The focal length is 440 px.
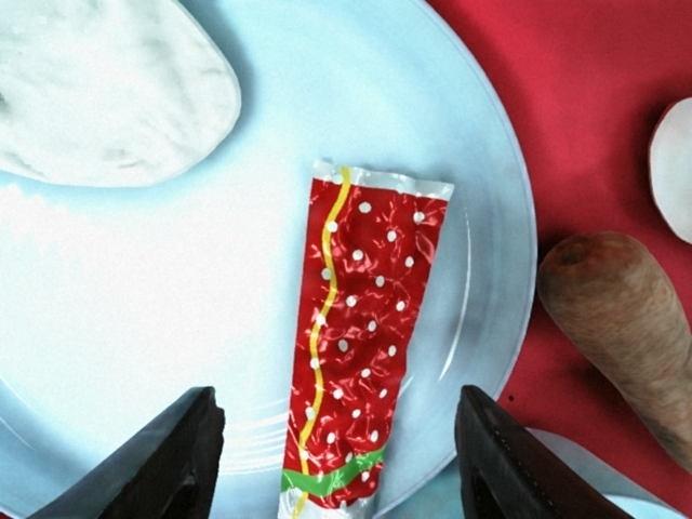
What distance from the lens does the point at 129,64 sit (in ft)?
0.333

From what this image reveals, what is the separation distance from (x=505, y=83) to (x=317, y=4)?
0.060m

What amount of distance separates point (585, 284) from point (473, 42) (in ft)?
0.254

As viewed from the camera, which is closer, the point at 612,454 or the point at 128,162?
the point at 128,162

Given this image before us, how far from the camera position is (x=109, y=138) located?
10.8cm

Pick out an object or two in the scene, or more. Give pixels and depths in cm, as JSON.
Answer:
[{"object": "brown root", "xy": [620, 282], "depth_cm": 12.2}]

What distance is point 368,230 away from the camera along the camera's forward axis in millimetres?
128

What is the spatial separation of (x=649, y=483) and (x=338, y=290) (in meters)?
0.164

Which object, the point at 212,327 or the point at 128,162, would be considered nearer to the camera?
the point at 128,162

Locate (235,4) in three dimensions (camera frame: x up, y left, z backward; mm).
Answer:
(67, 29, -117)

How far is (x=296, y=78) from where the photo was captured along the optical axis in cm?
12.4

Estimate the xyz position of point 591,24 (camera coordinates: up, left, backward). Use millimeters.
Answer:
(70, -73, -131)

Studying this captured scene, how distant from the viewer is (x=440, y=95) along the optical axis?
0.410ft

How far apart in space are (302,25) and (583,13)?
8.3 cm

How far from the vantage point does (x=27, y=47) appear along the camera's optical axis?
0.098 m

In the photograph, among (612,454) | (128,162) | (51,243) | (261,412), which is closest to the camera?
(128,162)

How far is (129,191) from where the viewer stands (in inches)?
5.04

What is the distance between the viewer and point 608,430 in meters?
0.175
